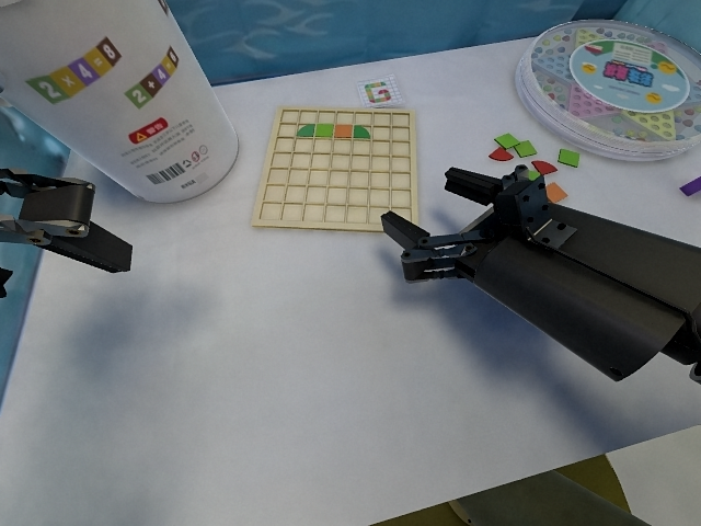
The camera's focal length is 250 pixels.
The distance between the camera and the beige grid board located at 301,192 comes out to 346 millimeters.
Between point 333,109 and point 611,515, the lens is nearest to point 611,515.
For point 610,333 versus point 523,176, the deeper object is point 523,176.
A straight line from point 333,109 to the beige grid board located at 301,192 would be 165 millimeters long.
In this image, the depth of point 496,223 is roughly 205 millimeters.
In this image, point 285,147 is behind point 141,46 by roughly 161 millimeters.
